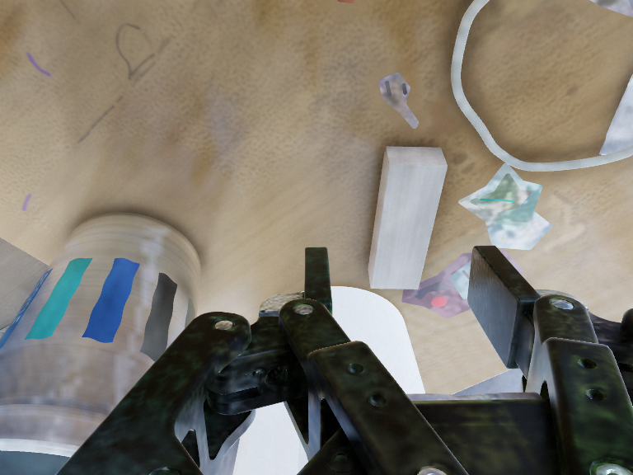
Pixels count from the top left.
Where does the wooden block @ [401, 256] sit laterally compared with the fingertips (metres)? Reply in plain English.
Should be 0.016m to the right.
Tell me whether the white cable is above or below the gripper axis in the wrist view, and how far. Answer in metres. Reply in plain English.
Just 0.070m up.
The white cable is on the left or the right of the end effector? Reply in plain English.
From what I can see, right.
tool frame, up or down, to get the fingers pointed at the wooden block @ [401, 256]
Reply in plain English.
You'd move down.
